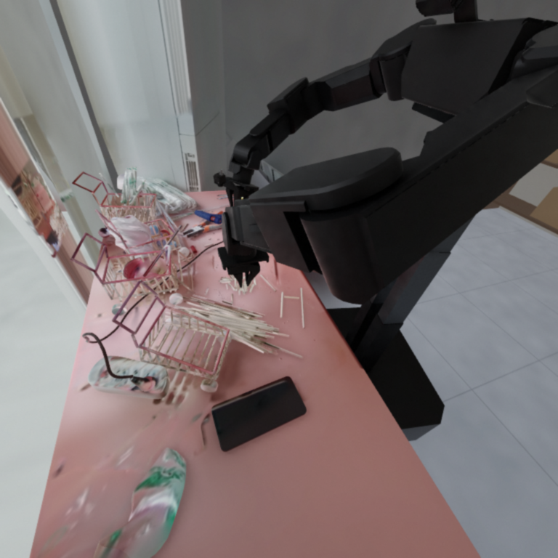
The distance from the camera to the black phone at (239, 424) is 434 mm.
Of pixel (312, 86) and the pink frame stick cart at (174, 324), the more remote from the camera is pixel (312, 86).
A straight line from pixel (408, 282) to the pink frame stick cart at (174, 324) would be 641 mm long.
